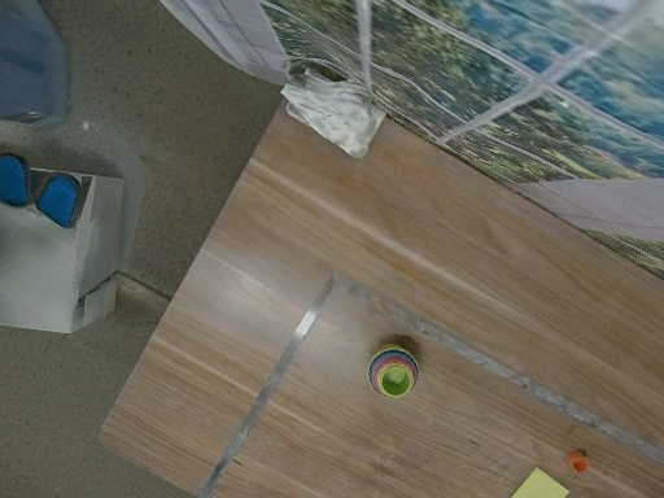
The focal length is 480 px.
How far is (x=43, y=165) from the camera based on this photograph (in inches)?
64.09

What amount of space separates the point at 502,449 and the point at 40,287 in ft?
4.222

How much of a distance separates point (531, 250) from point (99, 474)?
173.3cm

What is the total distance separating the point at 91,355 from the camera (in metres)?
1.703

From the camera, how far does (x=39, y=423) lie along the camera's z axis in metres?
1.731

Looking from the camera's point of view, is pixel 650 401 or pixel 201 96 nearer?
pixel 650 401

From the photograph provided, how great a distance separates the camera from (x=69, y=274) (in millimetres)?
1376

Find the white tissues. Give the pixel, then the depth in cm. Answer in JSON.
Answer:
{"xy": [341, 123], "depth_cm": 70.8}

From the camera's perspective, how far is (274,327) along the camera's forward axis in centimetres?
81.4

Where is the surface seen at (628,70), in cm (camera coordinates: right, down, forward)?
(15.4, -9.2, 24.7)

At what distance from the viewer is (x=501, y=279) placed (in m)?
0.804

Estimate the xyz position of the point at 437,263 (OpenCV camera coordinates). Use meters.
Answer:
(0.178, 0.025, 0.802)

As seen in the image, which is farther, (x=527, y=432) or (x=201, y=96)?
(x=201, y=96)

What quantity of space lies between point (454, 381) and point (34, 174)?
1252 millimetres

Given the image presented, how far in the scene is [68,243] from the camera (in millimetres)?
1366

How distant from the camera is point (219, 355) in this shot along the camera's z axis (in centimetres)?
81.9

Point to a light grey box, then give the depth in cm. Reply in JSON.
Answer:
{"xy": [44, 276], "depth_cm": 137.7}

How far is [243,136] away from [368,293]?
99.8 cm

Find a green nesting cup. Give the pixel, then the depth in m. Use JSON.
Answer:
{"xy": [394, 379], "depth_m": 0.773}

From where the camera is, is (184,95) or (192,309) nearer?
(192,309)
